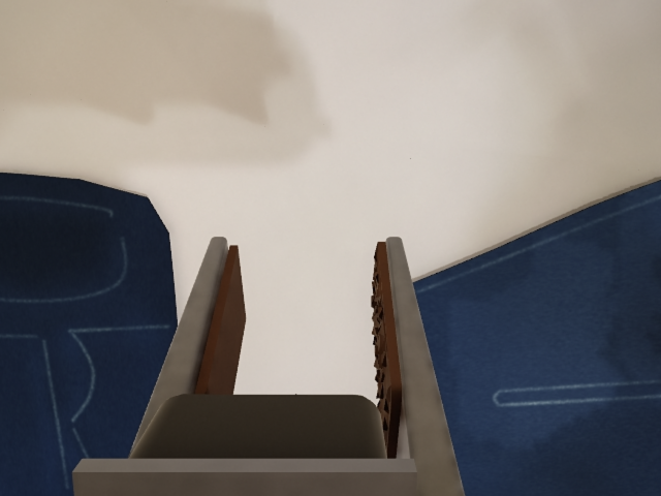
distance from camera to the spot at [548, 378]: 24.9 cm
the spot at [408, 450] camera depth: 10.4 cm
the spot at [428, 321] range from camera: 24.5 cm
